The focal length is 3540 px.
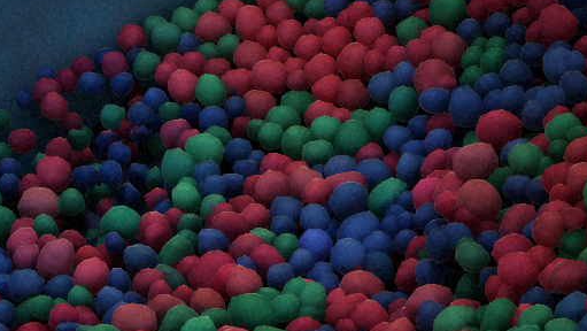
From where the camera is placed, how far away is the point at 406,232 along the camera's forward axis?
0.59 m

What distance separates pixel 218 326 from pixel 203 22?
0.233 feet

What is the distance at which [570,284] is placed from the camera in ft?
1.80

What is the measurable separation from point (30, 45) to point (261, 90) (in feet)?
0.14

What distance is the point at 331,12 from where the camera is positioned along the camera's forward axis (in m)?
0.62

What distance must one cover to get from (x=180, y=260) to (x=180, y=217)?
0.01 m

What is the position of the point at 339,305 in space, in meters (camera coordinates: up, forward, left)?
(-0.023, 0.577, -0.007)

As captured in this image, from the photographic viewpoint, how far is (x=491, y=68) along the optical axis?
59.9cm

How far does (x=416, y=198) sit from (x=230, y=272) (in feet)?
0.11

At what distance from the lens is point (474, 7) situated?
60.8cm

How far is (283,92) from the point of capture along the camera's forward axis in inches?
24.58

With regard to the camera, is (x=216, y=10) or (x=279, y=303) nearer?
(x=279, y=303)

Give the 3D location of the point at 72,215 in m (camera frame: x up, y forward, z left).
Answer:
(-0.009, 0.605, 0.038)

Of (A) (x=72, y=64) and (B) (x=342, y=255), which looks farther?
(A) (x=72, y=64)

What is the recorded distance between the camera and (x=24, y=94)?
0.62m

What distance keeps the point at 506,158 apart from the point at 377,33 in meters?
0.04

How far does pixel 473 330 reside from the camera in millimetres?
557

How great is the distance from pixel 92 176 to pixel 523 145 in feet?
0.26

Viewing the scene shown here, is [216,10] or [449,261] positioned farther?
[216,10]

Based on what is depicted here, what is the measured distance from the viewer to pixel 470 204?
1.881ft

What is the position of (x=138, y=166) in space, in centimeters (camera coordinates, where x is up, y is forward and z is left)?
(0.0, 61.6, 2.7)
